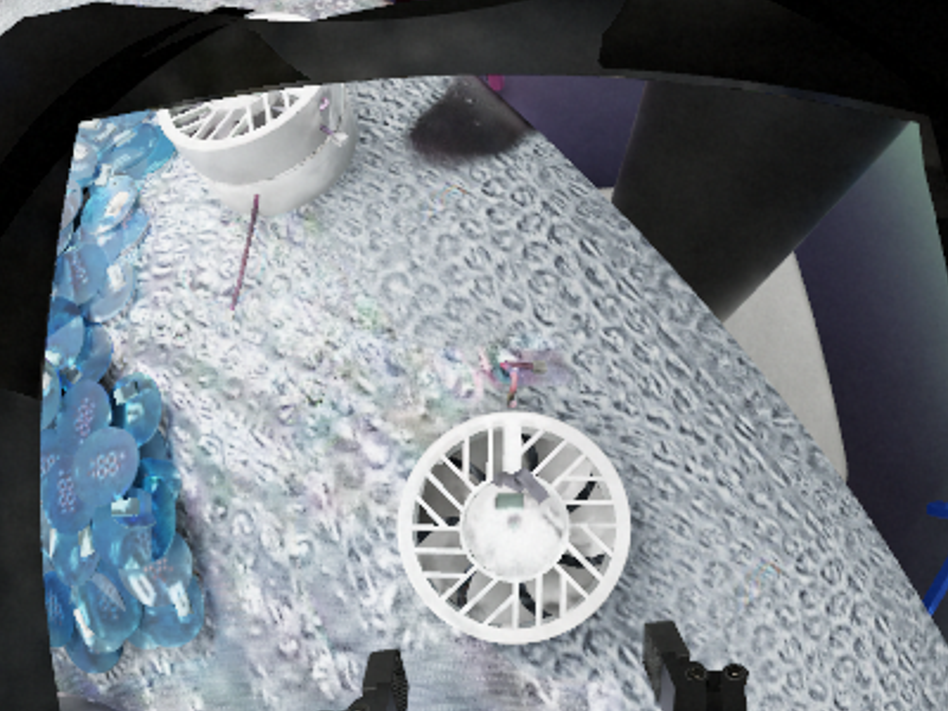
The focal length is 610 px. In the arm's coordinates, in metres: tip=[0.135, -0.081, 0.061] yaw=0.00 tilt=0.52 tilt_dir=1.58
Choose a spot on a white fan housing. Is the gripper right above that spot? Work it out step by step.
White fan housing: pixel (513, 517)
Spot straight below the gripper: (519, 631)
Gap right in the image ≈ 0.001 m
Gap up in the image ≈ 0.041 m
Image right, in the arm's axes = (cos(yaw), sin(yaw)) = (cos(0.00), sin(0.00)) = (1.000, 0.000)
Image up, in the arm's axes = (-sin(yaw), cos(yaw)) = (0.000, 1.000)
Move = gap right × image right + gap up × image up = 0.001 × (1.000, 0.000) + 0.041 × (0.000, 1.000) = (0.001, 0.041) m
Goal = tip + move = (0.135, -0.081) + (0.001, 0.041) = (0.136, -0.040) m
Distance to move = √(0.001² + 0.041²) = 0.041 m
Lined up (within 0.02 m)? 0.041 ≥ 0.02, so no
